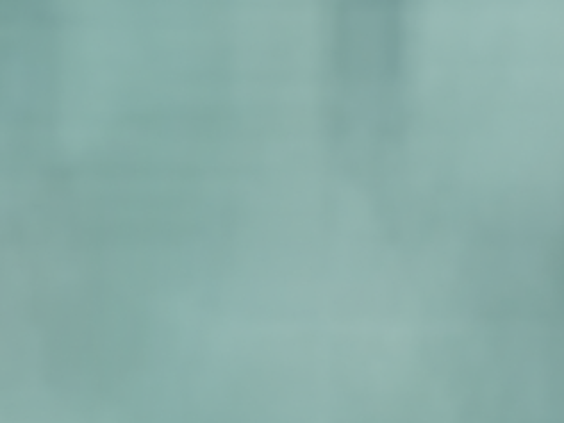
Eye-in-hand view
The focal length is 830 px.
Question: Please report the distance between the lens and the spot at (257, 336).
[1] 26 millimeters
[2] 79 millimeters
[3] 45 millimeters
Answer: 2

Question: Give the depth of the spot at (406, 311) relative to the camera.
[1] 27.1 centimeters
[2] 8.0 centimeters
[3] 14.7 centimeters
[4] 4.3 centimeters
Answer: 2

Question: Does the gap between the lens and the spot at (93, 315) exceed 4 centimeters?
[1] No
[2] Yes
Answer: 2

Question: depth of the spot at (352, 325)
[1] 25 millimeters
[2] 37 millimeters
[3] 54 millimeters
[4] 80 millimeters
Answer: 4

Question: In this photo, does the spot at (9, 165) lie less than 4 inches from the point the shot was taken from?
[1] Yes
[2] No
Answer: 1

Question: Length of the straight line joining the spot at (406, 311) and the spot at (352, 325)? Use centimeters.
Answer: 0.5 centimeters

